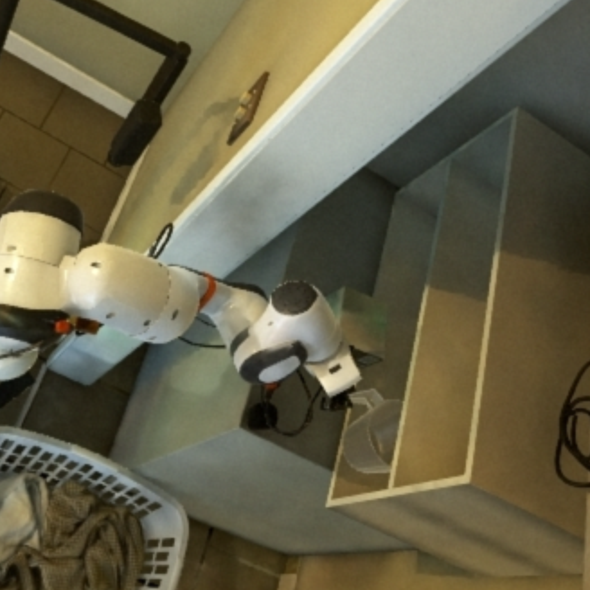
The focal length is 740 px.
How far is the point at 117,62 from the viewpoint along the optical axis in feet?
7.31

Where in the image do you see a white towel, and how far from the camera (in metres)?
(4, 522), 1.746 metres

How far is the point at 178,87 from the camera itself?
2.26m

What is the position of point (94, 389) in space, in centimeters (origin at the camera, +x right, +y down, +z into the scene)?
(-56.8, 26.7, 207.4)

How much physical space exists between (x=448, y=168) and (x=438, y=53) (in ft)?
2.49

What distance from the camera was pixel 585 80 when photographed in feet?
4.64

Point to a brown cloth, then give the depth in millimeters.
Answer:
[101,565], 1821 millimeters

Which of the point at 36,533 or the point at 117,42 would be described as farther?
the point at 117,42

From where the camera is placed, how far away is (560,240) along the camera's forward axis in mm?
1395

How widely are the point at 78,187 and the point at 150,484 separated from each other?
3.156 feet

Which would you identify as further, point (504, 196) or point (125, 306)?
point (504, 196)

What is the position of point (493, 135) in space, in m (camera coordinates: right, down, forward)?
(0.398, -0.321, 1.531)

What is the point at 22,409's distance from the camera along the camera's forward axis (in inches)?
76.61

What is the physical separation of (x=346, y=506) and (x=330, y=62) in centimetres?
79.7

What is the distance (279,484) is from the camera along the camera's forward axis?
5.201 feet

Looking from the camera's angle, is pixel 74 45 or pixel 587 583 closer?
pixel 587 583

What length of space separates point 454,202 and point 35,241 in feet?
3.03

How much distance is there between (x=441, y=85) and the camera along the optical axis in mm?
896

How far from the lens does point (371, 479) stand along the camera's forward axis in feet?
4.76

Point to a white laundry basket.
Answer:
(166,515)
